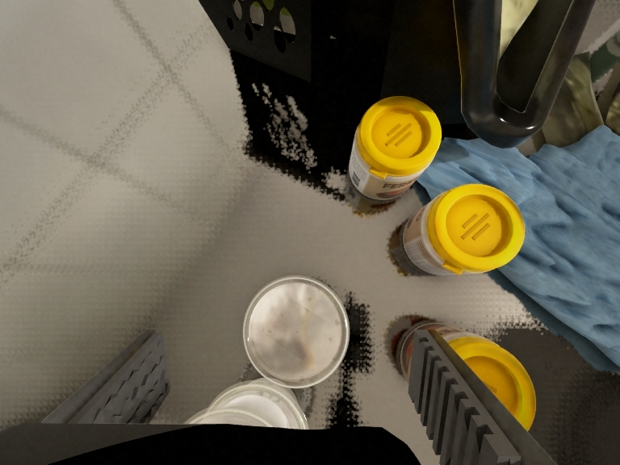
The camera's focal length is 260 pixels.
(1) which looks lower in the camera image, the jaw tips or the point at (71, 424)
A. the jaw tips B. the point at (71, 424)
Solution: B
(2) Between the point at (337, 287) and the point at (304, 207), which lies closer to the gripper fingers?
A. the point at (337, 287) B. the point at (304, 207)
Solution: A
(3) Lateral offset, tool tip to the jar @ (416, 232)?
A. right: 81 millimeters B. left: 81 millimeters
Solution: A
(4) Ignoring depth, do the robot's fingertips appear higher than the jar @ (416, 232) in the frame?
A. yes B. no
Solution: B
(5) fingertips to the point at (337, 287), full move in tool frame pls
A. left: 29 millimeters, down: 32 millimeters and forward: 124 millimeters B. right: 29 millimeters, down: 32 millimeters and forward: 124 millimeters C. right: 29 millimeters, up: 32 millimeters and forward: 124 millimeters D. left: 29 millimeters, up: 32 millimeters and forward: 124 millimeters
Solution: B
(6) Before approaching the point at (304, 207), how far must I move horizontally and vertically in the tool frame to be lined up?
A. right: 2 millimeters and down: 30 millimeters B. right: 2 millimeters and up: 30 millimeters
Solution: B
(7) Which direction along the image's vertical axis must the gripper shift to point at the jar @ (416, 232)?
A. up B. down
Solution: A
